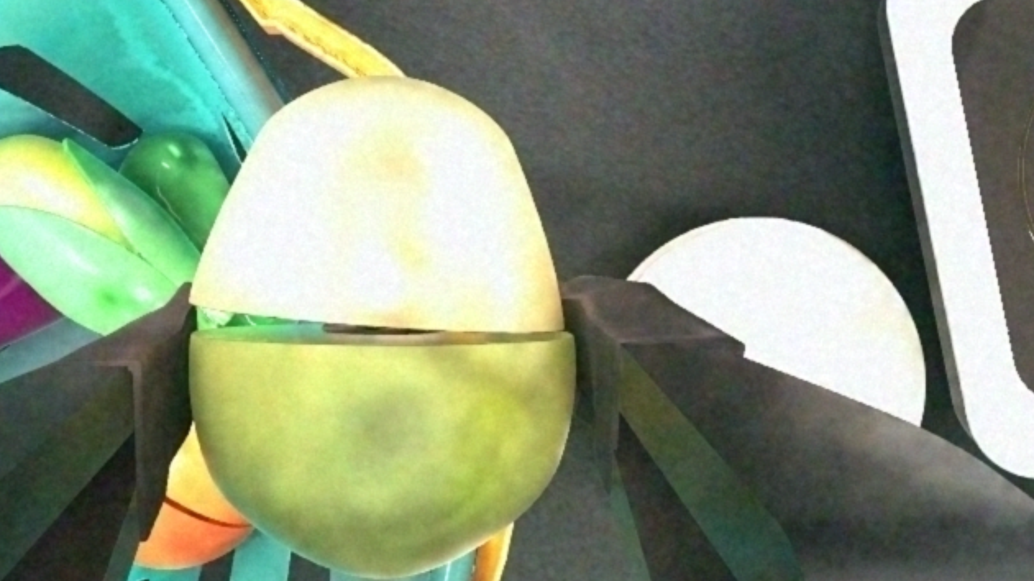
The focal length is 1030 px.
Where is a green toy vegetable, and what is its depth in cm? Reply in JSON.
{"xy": [74, 217], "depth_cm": 26.1}
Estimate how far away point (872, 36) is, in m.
0.32
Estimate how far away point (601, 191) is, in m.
0.32
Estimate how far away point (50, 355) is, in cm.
32.4
